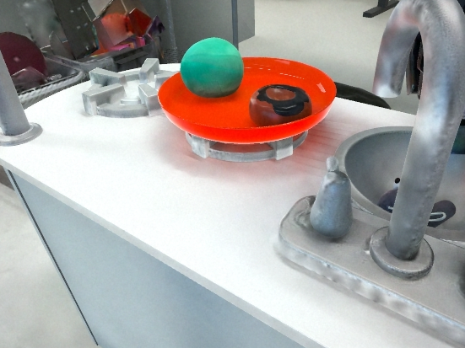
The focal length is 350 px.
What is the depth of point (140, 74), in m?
0.48
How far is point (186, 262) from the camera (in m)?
0.24
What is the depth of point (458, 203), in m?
0.34
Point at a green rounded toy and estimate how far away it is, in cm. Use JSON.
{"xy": [222, 72], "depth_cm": 36.0}
